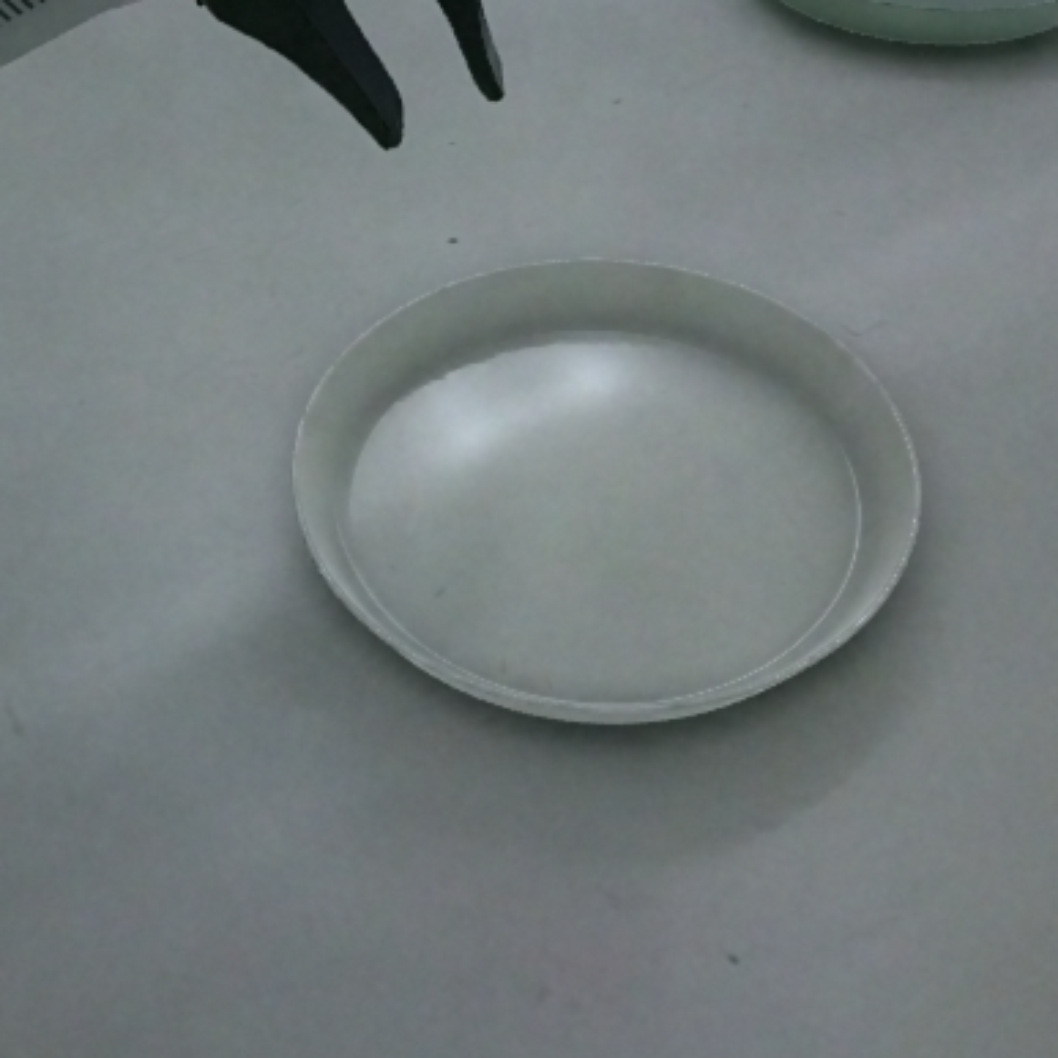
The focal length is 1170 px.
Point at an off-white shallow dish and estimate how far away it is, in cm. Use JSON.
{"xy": [474, 466], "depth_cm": 37.2}
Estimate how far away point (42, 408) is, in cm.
40.2
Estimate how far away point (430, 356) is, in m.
0.404
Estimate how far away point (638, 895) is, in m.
0.284
